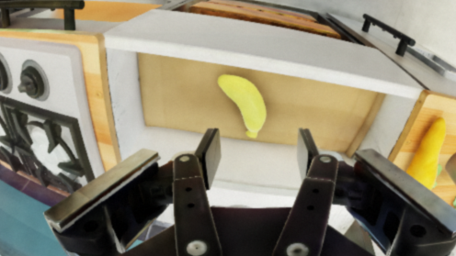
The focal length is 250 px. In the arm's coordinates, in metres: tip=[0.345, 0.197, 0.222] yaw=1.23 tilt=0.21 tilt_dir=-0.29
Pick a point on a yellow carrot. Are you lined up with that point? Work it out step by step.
Yellow carrot: pixel (428, 148)
Spot straight below the gripper: (260, 60)
Gap right in the image: about 0.182 m
Gap up in the image: about -0.059 m
Image right, in the arm's axes = (cos(yaw), sin(yaw)) = (cos(1.23), sin(1.23)) = (0.334, 0.942)
Image up, in the arm's axes = (-sin(yaw), cos(yaw)) = (-0.942, 0.334)
Move = gap right * image right + gap up * image up = 0.182 * (0.334, 0.942) + (-0.059) * (-0.942, 0.334) = (0.116, 0.152) m
New position = tip + move = (0.345, 0.197) + (0.116, 0.152) = (0.461, 0.349) m
Length of the move = sqrt(0.116^2 + 0.152^2) = 0.191 m
Lined up (within 0.02 m)? 0.191 >= 0.02, so no
